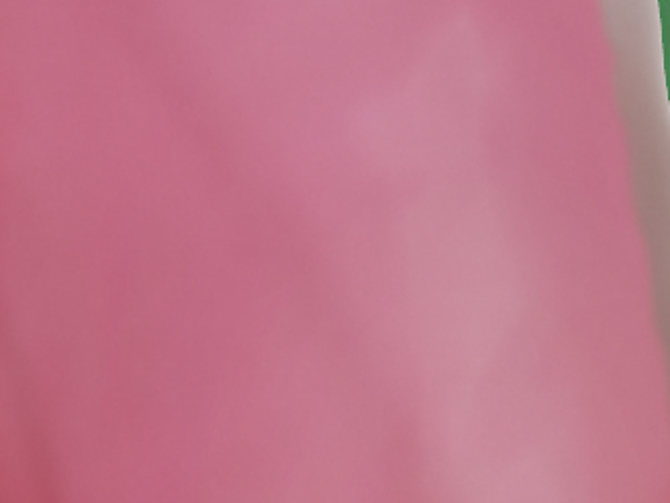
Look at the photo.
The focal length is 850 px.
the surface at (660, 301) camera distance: 7.8 centimetres
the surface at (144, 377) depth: 7.3 centimetres
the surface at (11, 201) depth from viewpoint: 8.6 centimetres
